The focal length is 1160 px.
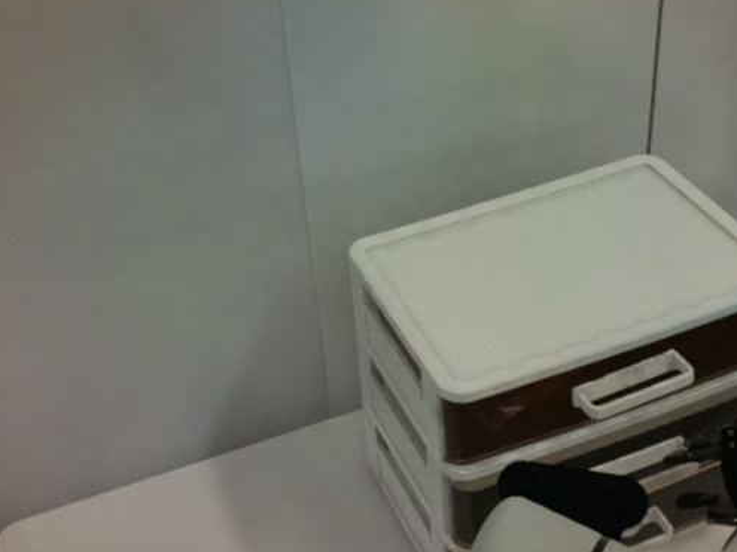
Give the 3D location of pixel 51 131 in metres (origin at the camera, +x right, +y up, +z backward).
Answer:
(-0.281, 0.128, -1.016)

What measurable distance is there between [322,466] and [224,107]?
429mm

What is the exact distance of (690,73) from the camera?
4.125 ft

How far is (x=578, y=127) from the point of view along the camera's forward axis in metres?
1.245

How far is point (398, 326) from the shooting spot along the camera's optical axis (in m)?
1.009

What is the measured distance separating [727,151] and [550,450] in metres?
0.508

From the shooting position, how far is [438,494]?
104.6 centimetres

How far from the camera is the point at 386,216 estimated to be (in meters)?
1.224

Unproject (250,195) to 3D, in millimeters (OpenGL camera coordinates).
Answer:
(-116, 79, -1144)

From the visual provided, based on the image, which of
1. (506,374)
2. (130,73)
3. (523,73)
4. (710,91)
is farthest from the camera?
(710,91)

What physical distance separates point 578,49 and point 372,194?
25.6cm

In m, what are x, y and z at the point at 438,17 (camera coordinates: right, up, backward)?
(0.067, 0.248, -1.106)

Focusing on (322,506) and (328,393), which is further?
(328,393)

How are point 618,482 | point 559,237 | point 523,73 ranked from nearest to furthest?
1. point 618,482
2. point 559,237
3. point 523,73

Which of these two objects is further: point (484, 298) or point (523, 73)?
point (523, 73)

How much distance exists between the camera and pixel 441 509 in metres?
1.051

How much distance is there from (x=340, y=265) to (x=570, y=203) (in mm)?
256

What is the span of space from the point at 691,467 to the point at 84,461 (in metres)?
0.624

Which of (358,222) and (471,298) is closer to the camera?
(471,298)

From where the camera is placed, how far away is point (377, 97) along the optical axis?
3.723 ft

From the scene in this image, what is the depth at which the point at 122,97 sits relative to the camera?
40.42 inches

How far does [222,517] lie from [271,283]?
0.832 ft

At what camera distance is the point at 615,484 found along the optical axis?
76.5 centimetres
